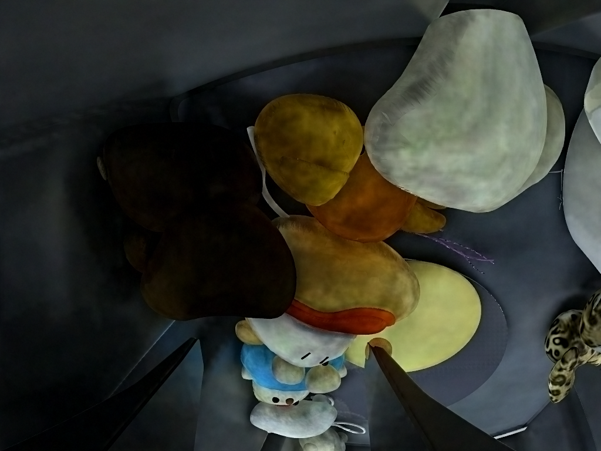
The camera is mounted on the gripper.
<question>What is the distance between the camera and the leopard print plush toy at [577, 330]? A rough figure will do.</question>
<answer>7cm</answer>
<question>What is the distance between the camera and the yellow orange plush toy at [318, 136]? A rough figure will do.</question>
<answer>4cm</answer>
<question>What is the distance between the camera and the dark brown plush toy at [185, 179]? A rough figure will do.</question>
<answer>5cm</answer>
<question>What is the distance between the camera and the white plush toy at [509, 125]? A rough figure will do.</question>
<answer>3cm</answer>
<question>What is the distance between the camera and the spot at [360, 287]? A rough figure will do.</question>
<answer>7cm</answer>
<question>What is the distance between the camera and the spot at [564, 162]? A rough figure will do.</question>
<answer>6cm</answer>
